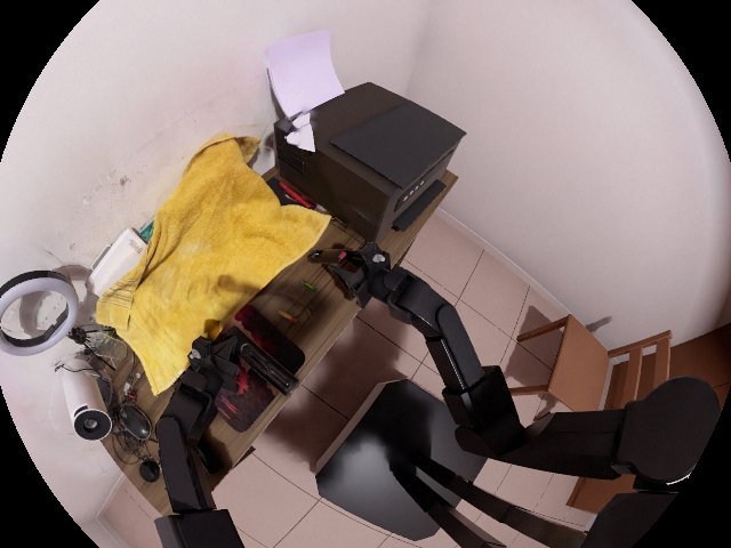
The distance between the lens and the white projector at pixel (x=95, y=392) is 12.0 inches.
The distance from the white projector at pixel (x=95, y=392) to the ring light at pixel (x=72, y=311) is 7.5 inches.
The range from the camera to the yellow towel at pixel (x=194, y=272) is 20.5 inches.
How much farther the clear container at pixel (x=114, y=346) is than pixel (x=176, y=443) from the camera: 5.5 inches.
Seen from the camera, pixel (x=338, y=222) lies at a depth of 26.3 inches.
